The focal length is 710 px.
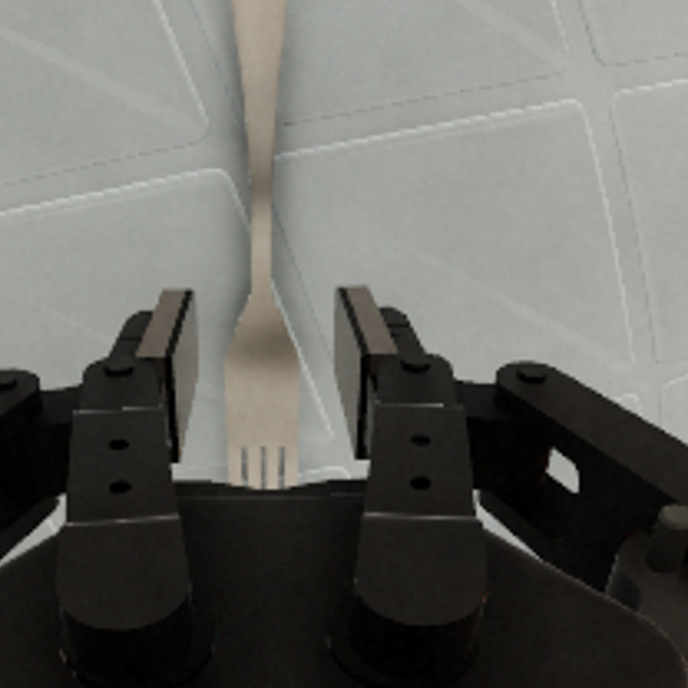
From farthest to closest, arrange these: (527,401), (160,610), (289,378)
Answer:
(289,378)
(527,401)
(160,610)

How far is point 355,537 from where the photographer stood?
80mm

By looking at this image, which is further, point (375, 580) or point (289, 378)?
point (289, 378)

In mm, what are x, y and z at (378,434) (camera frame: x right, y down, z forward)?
(4, 11, 89)

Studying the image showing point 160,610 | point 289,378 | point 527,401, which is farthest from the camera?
point 289,378

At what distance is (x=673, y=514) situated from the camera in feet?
0.265

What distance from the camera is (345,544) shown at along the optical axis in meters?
0.079

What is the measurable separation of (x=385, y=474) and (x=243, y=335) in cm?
14.4

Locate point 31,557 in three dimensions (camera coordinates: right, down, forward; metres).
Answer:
(-0.033, 0.025, 0.072)

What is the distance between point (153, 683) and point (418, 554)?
0.087 feet

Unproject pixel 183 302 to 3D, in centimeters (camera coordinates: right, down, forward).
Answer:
(-3.3, -0.8, 14.3)

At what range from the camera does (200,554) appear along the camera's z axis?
0.249ft

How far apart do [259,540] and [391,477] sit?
1.6cm

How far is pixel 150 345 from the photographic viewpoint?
0.124 meters

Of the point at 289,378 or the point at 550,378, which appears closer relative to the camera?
the point at 550,378

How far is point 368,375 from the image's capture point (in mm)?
125

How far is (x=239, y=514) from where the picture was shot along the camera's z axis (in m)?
0.083

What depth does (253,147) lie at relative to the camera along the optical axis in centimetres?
19.3

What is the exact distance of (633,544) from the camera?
0.087 m

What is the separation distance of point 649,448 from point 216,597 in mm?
61

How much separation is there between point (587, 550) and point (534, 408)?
0.075 ft

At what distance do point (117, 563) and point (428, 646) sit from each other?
2.9 cm

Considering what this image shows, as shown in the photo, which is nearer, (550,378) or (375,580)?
(375,580)
